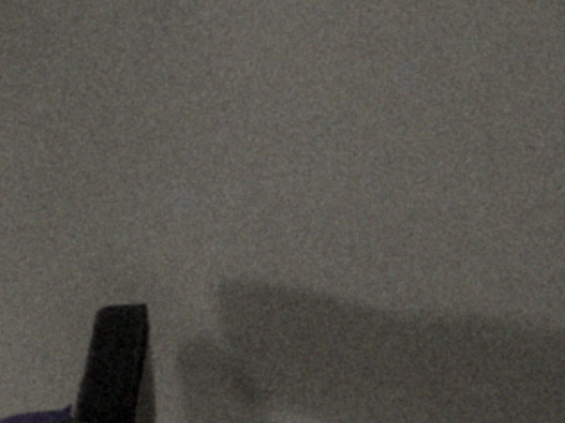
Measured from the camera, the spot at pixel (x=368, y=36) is 0.14 m away.
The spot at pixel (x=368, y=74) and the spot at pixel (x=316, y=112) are 0.01 m apart.
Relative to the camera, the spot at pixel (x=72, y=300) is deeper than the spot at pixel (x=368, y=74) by 0.04 m.
